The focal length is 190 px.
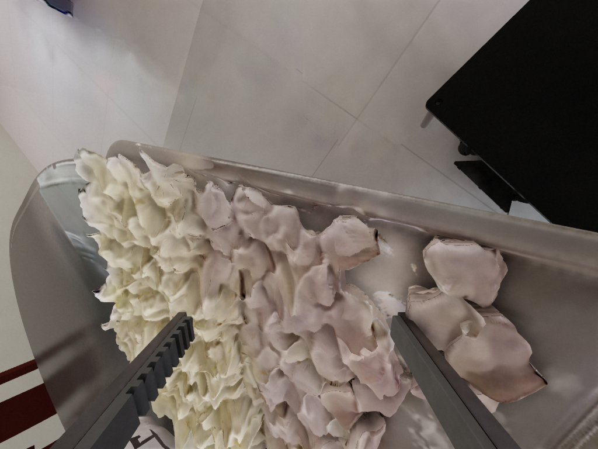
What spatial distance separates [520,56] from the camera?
0.334 metres

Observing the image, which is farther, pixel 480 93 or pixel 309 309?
pixel 480 93

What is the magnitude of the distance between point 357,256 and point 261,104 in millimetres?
1022

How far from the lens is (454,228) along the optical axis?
7.5 cm

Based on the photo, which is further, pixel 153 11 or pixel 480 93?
pixel 153 11

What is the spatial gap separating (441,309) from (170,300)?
16.0cm

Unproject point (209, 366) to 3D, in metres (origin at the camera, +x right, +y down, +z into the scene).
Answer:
(-0.068, 0.109, 0.147)

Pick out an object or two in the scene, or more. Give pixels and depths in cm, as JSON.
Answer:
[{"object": "folded dumpling", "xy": [460, 276], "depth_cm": 7.3}]

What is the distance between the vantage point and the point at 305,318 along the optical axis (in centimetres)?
10.9

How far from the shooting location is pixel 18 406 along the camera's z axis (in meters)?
0.801

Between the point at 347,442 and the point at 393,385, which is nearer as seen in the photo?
the point at 393,385

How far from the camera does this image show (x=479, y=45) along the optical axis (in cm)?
57.8

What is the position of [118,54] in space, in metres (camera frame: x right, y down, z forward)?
(-1.163, -1.095, 1.246)

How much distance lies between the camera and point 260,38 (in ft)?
2.775

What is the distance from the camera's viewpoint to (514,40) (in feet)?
1.091

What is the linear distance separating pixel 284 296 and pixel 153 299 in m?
0.128

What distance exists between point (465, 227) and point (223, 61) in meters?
1.256

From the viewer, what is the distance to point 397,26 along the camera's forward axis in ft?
2.121
